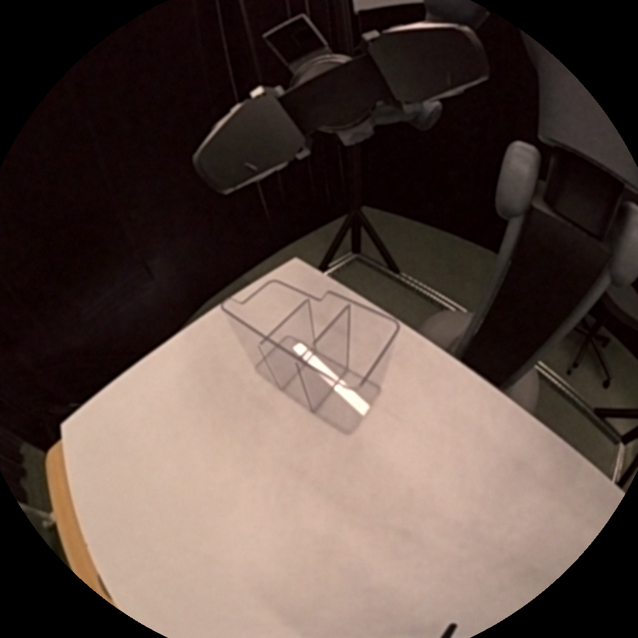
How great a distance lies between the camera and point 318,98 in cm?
7.4

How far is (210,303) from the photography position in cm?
141.0

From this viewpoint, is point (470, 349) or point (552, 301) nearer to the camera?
point (552, 301)

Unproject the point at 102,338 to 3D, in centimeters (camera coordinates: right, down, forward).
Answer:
(-113.1, 10.3, 91.3)

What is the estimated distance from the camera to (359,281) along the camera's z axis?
1.406 metres

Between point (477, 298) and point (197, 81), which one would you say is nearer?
point (197, 81)

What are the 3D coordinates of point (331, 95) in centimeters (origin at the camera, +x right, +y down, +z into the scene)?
(0.5, -9.6, 7.3)

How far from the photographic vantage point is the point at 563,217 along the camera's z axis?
7.85 inches

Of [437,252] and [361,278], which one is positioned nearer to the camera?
[361,278]

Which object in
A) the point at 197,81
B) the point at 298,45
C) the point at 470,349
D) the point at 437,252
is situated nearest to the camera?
the point at 298,45

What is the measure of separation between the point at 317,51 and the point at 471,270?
165.6 cm

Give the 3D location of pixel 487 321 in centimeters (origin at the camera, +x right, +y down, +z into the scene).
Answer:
(37.7, 0.5, 45.5)

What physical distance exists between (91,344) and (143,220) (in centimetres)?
69.7

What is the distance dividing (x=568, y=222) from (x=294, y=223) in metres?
1.710

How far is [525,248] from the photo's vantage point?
0.280 metres

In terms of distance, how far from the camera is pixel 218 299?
1.426m

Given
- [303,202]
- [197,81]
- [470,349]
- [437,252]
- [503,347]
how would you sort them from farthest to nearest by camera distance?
[303,202] > [437,252] > [197,81] > [470,349] > [503,347]

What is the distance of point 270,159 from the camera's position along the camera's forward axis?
0.042m

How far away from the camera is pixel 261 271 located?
5.169 feet

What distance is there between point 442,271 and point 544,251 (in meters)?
1.268

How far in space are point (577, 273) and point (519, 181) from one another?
0.548 ft

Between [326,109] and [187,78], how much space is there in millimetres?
1383

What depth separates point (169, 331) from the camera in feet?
3.959
